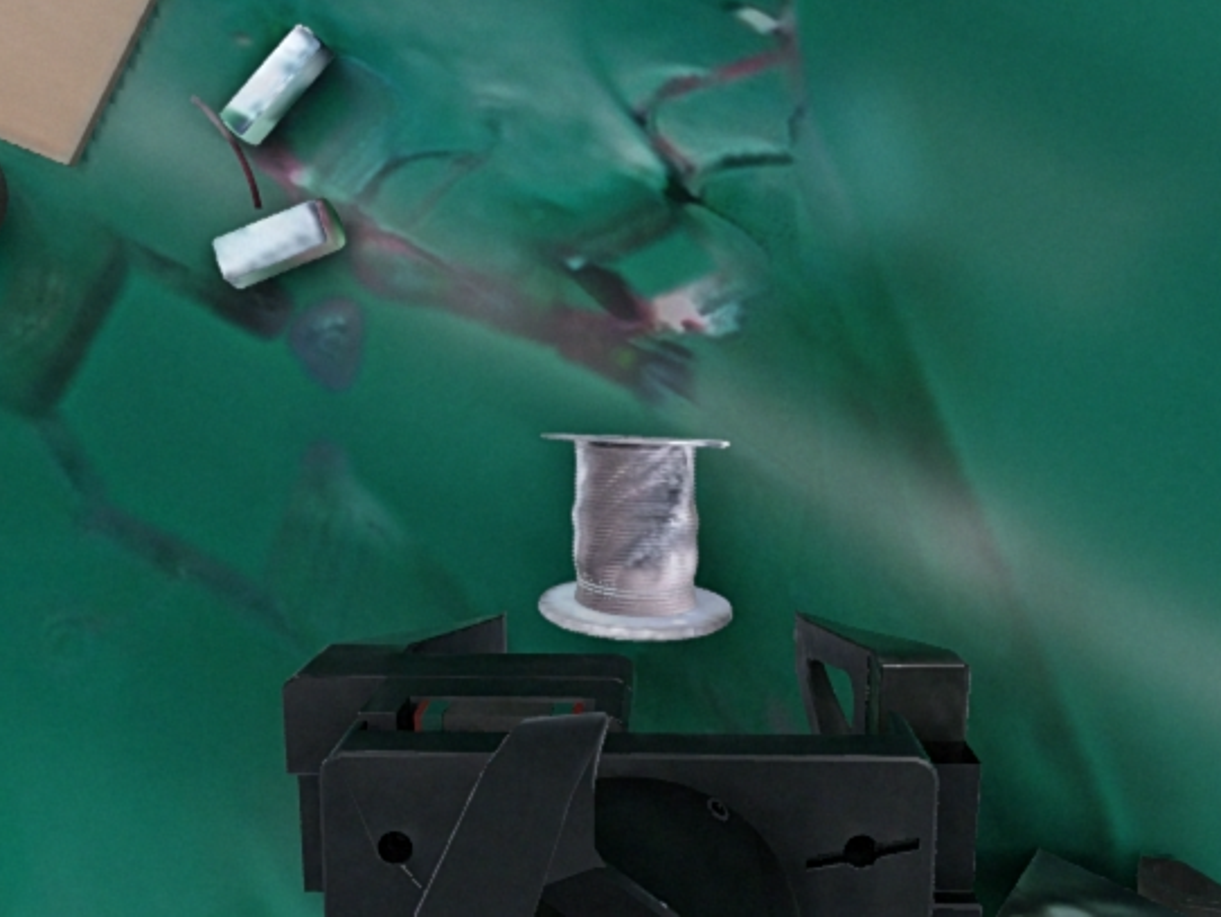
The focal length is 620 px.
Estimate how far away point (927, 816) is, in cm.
10.0
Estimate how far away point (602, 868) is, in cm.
6.9
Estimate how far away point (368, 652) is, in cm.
12.8
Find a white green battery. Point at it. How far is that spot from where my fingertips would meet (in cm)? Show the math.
Where the fingertips would meet: at (649, 633), depth ~ 20.2 cm
White green battery: at (293, 57), depth ~ 24.3 cm
Ahead = object depth - fingertip depth = 24.3 - 20.2 = 4.1 cm
Right of the fingertips ~ -14.0 cm
Down from the fingertips ~ -20.9 cm
Total distance = sqrt(ahead**2 + right**2 + down**2) = sqrt(4.1**2 + (-14.0)**2 + (-20.9)**2) = 25.5 cm
